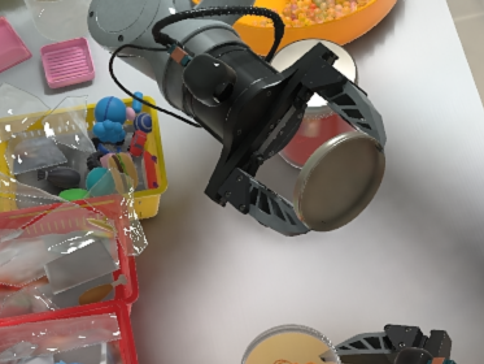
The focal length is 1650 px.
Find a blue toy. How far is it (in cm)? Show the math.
Pixel: (113, 113)
Opposite edges: (95, 108), (139, 112)
Size in the image = √((139 − 95)² + (112 − 108)²) = 44 px
Real size ≈ 4.2 cm
Distance from the camera = focal length × real size ÷ size in the image = 1650 × 4.2 ÷ 44 = 157.5 cm
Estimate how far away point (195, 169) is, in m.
1.58
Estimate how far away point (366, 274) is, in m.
1.51
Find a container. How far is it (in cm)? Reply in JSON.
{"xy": [57, 274], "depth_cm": 144.0}
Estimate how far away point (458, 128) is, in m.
1.60
